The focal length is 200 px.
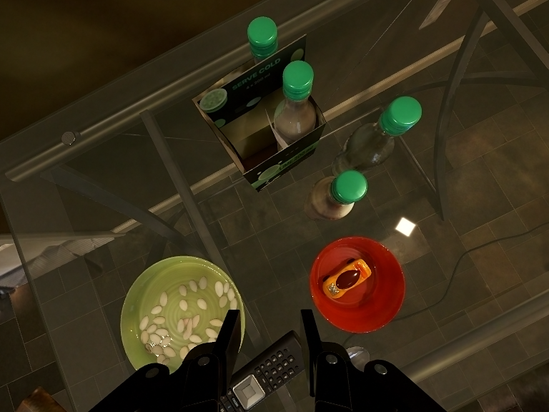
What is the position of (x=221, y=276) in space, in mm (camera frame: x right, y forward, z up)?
(-81, 312, -109)

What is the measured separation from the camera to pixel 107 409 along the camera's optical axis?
0.065 meters

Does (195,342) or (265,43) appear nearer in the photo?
(265,43)

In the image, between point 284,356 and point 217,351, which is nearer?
point 217,351

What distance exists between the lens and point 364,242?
0.279 meters

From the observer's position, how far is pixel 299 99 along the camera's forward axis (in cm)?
17.7

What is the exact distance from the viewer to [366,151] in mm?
210

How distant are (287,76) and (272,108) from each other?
2.98 inches

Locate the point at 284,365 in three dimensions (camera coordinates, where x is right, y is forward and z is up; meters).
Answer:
(0.014, 0.274, -0.216)

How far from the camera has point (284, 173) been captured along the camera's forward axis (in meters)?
0.320

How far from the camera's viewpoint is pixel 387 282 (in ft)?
0.918

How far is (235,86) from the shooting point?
176 mm

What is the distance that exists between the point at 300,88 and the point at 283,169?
13.9 centimetres

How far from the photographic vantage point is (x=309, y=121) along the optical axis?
218 mm

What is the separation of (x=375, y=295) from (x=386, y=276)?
3.3cm

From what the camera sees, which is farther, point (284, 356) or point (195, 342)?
point (195, 342)

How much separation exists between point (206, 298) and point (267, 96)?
29.2 centimetres
